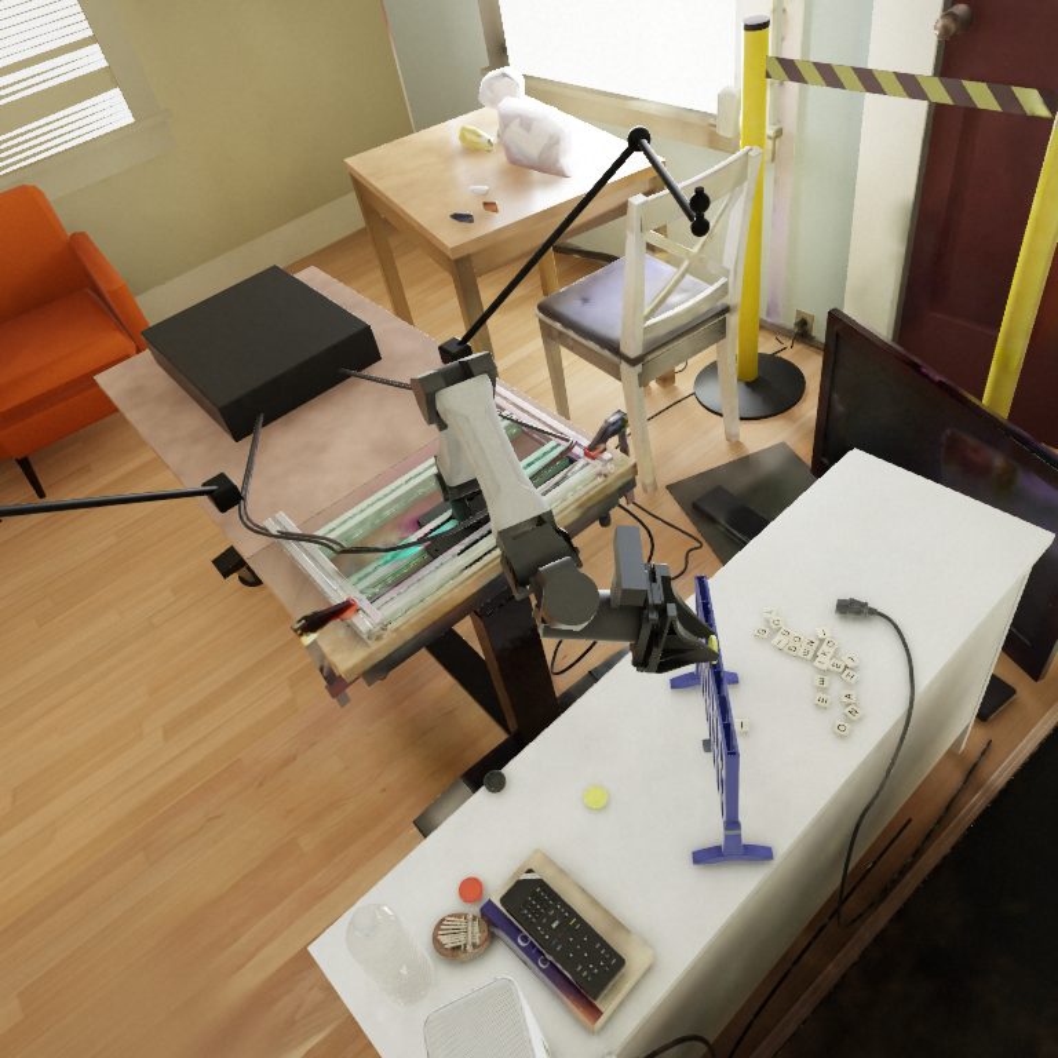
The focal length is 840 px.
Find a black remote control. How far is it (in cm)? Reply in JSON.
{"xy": [591, 970], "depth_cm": 95.1}
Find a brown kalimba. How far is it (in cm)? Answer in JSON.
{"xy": [469, 936], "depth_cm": 102.8}
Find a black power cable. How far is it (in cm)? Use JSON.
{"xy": [853, 605], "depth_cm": 127.8}
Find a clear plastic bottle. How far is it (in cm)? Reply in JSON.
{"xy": [387, 955], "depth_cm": 89.8}
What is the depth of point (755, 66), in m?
2.020
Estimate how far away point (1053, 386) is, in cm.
220.2
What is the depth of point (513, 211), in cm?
220.6
